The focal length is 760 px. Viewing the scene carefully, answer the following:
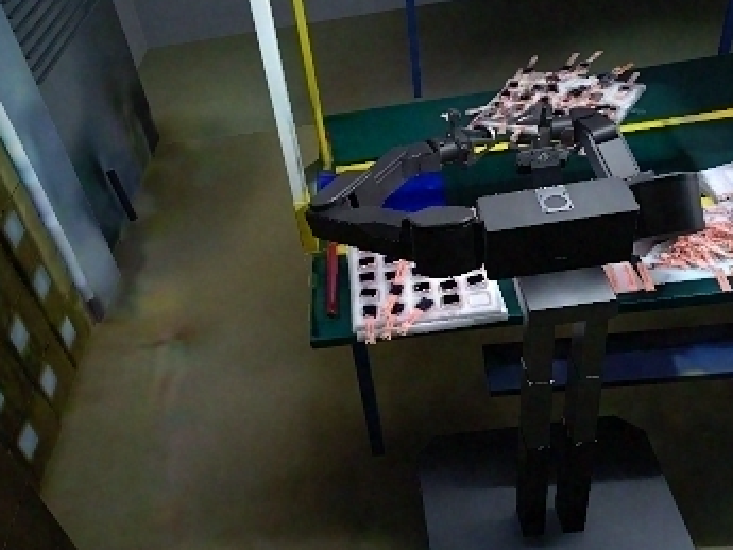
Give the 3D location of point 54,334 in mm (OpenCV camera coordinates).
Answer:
(-1162, 223, 2689)

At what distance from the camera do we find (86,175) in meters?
3.18

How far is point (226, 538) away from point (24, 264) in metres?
1.18

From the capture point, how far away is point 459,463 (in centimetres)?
204.7

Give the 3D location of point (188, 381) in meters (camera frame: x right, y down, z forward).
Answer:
(-0.671, 0.399, 2.741)

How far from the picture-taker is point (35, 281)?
2.60 meters

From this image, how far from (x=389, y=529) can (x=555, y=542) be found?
0.52 meters

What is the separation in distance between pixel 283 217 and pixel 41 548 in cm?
194.0

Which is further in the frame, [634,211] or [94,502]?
[94,502]

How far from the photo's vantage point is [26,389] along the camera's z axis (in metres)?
2.41

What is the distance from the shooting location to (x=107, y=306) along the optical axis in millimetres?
3093

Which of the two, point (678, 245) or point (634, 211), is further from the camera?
point (678, 245)

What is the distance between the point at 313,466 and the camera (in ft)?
7.82

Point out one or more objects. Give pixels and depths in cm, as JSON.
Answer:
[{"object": "watches", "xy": [527, 98], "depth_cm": 256.9}]

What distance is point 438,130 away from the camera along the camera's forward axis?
2.54 m

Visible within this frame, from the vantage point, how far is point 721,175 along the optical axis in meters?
2.14

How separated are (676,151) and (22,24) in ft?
7.38
